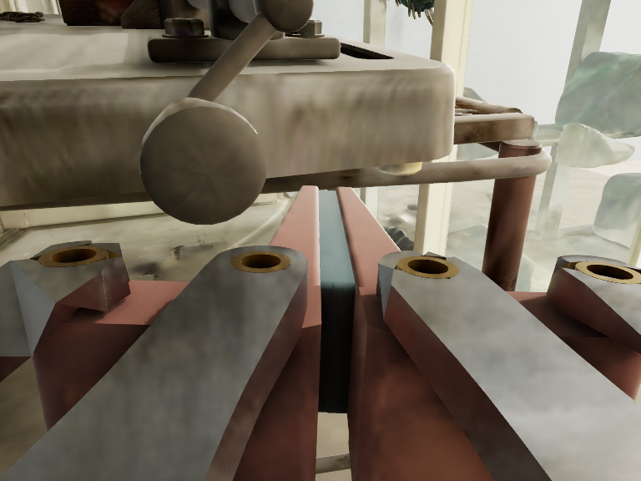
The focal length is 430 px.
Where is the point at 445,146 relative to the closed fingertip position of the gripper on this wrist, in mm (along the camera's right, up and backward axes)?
(59, 43, -99)

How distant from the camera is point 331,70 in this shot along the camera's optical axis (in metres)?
0.179

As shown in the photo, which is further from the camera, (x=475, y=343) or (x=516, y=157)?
(x=516, y=157)

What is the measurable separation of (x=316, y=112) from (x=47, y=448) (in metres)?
0.169

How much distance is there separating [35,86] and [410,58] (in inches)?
6.65

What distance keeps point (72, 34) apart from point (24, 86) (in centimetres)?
20.1

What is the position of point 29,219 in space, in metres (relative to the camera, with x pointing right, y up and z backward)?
(-1.038, 0.076, -1.534)

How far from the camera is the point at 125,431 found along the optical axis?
21mm

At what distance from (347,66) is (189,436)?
19.3 centimetres

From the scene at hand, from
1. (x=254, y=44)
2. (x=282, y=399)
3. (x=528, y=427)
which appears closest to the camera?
(x=528, y=427)

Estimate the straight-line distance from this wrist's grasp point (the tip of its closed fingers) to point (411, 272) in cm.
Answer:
7.0

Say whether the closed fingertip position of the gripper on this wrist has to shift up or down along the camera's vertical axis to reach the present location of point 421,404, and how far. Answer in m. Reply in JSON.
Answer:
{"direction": "down", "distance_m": 0.019}

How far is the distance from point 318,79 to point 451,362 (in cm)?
16.2

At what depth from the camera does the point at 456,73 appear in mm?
692

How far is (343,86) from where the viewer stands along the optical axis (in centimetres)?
17.7

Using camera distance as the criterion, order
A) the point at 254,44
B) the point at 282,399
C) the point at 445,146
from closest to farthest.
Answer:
the point at 282,399
the point at 254,44
the point at 445,146

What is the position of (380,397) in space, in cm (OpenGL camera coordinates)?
(0.6, -1.5, -4.2)

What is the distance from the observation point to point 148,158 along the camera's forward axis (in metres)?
0.086

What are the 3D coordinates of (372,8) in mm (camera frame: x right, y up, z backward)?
(107, 476, -885)

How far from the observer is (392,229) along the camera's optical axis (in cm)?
108.5

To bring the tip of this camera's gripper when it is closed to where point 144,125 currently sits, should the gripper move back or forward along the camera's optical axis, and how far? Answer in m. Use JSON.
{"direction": "forward", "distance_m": 0.046}

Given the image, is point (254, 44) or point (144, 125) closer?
point (254, 44)

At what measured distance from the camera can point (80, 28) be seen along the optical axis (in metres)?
0.339

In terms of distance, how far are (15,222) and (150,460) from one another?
1.851 metres

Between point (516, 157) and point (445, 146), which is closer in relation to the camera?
point (445, 146)

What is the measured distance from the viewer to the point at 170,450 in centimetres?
2.0

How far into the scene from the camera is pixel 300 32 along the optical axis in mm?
187
